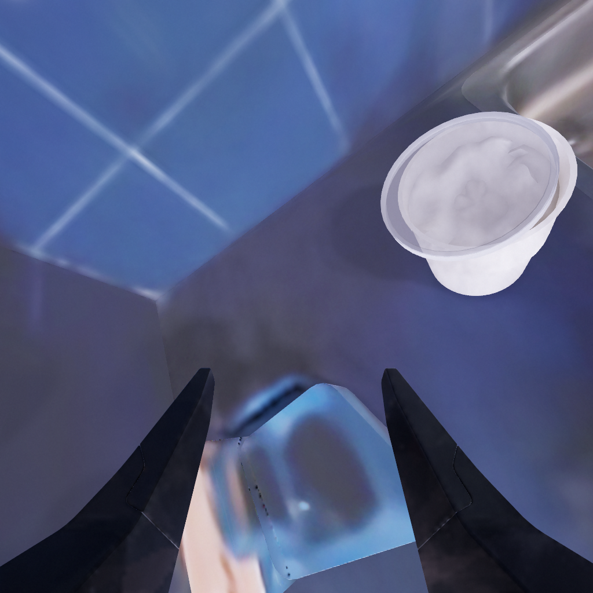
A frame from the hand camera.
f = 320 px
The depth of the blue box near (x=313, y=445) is thirty-one centimetres.
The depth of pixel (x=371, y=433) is twenty-nine centimetres.
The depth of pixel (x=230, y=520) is twenty-nine centimetres.
